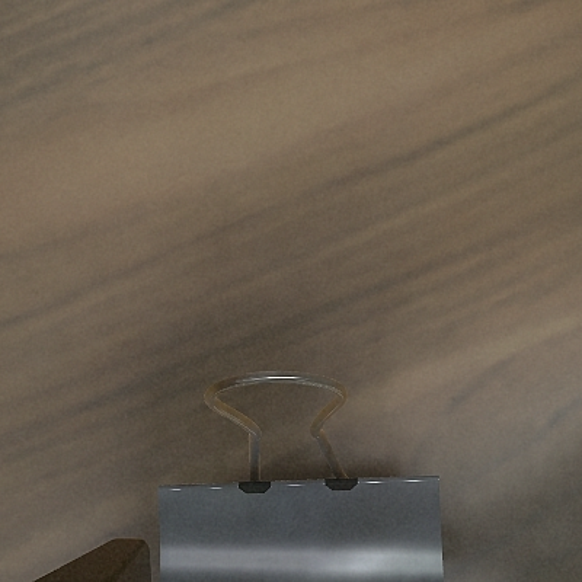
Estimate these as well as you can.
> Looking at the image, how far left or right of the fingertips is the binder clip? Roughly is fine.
Roughly 2 cm to the left.
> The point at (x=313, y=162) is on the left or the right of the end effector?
Left!
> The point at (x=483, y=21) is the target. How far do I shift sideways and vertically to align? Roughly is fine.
Shift it 2 cm to the right and 8 cm up.
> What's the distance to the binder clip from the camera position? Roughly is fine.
Depth: 16 cm.
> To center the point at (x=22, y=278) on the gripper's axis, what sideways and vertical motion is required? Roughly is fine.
Roughly 9 cm to the left and 2 cm up.
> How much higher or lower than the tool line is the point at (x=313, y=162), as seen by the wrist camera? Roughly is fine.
Offset is 4 cm up.
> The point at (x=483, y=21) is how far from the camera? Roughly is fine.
Looks like 21 cm.
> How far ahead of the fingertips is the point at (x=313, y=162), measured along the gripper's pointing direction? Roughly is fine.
Close to 11 cm.
